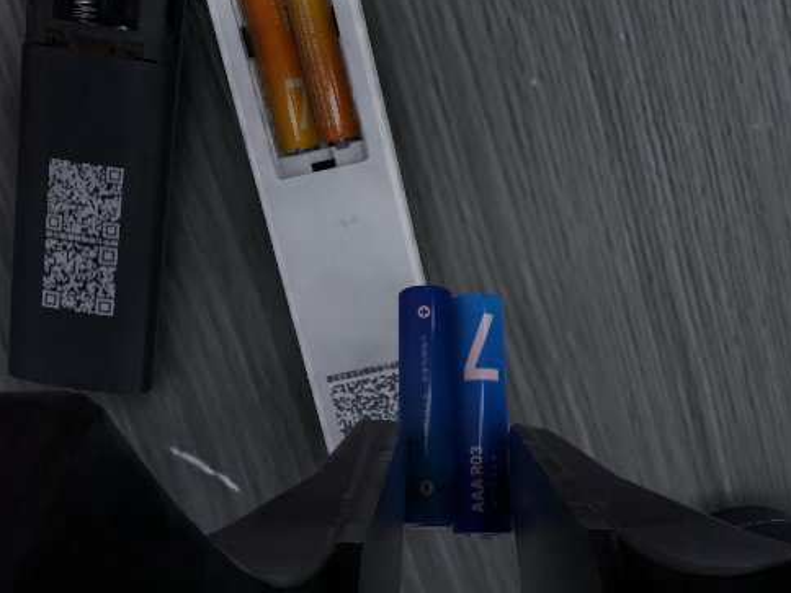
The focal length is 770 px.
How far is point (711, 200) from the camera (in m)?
0.215
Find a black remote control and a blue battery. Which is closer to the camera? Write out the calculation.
Black remote control: at (66, 280), depth: about 20.5 cm
Blue battery: at (433, 343), depth: about 14.0 cm
Comparison: 14.0 < 20.5
Answer: blue battery
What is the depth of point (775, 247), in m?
0.217
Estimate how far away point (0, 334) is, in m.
0.225
